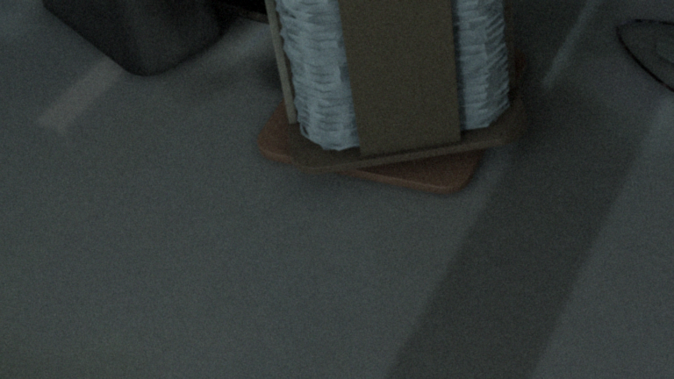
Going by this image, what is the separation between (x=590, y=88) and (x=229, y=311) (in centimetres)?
43.1

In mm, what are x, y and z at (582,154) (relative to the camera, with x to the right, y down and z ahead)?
(231, -33, 1145)

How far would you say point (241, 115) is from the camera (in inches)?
48.99

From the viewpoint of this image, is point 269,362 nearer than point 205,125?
Yes

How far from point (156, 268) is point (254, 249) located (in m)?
0.09

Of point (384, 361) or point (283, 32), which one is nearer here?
point (384, 361)

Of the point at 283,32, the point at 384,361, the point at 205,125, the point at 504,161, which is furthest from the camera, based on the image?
the point at 205,125

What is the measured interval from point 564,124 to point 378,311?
0.29 m

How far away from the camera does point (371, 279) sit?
106.3 centimetres

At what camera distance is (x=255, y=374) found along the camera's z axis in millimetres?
1003

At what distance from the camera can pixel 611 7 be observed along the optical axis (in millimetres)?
1303

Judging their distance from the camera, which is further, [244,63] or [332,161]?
[244,63]

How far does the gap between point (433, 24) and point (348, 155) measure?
16.3cm

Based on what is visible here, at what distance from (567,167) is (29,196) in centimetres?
52.0

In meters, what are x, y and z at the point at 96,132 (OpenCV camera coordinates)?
(-0.247, -0.058, 1.251)

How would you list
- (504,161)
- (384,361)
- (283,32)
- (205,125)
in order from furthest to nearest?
(205,125), (504,161), (283,32), (384,361)

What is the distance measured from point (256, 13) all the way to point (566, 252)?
492 millimetres

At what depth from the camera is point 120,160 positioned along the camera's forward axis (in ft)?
3.99

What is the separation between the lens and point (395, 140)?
1.11 metres

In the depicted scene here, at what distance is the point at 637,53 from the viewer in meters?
1.24

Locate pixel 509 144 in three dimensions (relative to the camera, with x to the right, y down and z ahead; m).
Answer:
(0.165, -0.043, 1.167)

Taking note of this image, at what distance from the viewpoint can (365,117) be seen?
109.3 centimetres

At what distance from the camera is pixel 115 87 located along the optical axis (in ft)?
4.27
